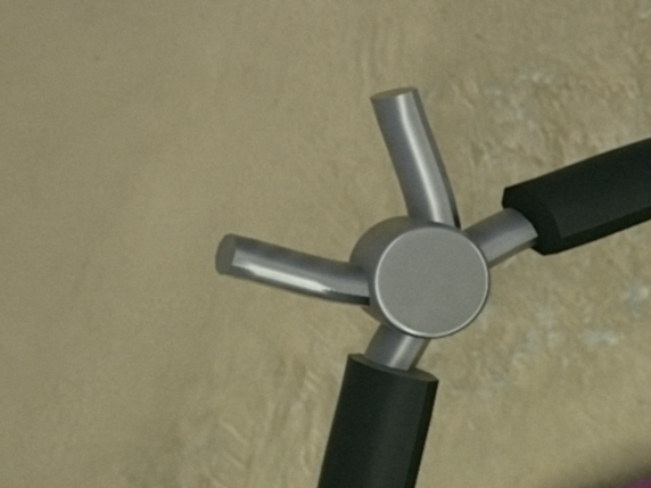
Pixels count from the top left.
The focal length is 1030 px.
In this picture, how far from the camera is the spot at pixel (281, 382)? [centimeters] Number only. 27.2
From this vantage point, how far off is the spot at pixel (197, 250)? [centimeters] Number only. 28.3
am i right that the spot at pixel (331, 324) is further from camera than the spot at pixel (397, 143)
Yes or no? yes
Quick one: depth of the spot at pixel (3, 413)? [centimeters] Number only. 28.2
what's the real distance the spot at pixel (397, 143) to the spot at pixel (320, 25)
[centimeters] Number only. 16.1
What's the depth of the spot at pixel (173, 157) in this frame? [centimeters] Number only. 28.9
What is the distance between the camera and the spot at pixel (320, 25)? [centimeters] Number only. 28.9
